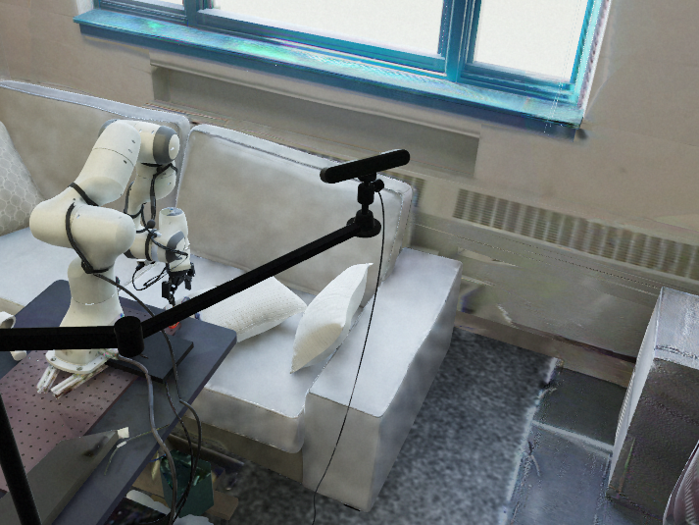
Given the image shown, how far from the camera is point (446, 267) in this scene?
273.6cm

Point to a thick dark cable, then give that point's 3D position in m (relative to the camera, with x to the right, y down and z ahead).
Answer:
(174, 505), at (-0.428, 0.591, 1.810)

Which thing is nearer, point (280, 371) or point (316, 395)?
point (316, 395)

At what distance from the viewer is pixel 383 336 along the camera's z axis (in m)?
2.42

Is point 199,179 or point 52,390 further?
point 199,179

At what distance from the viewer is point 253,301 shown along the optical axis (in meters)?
2.43

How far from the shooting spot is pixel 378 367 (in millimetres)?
2310

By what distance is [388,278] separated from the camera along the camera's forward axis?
8.782 feet

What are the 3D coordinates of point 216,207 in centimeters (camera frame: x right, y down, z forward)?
(-51.4, -21.2, 280.3)

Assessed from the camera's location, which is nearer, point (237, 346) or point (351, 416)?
point (351, 416)

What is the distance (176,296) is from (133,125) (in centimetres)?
88.7

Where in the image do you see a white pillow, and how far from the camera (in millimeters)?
(324, 315), 2292 millimeters

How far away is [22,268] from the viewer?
273.4 centimetres

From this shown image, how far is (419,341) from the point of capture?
242.1 cm

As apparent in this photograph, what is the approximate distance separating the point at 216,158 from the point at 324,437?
3.766ft

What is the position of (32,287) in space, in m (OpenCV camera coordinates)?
(-1.140, 0.087, 2.638)

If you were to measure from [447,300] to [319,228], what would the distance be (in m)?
0.54

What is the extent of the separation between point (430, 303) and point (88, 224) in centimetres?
127.0

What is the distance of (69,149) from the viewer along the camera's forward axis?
9.782ft
